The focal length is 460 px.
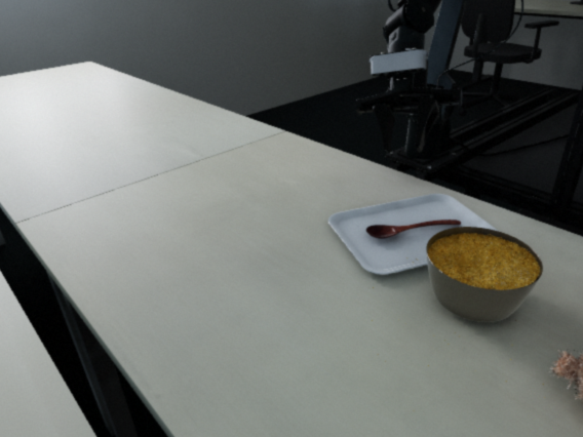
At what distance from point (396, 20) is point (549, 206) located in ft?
1.571

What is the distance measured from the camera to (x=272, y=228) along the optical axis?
852 mm

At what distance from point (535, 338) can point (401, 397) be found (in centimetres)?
21.0

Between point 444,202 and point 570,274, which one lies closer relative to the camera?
point 570,274

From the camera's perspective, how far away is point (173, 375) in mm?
563

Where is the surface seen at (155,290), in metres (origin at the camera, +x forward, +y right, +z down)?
(0.706, -0.211, 0.112)

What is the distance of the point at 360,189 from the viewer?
0.976 m

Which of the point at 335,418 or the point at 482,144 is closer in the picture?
the point at 335,418

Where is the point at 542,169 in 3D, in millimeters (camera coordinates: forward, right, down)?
(1032, 569, -110)

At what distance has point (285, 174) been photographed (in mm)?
1051

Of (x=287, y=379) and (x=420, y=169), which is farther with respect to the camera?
(x=420, y=169)

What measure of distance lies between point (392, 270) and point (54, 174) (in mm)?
842

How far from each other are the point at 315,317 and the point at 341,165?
0.521m

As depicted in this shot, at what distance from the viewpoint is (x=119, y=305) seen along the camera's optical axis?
2.232 ft

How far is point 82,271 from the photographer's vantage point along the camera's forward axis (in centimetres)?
75.6

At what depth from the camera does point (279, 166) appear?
1.091 metres

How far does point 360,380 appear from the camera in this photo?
549 mm

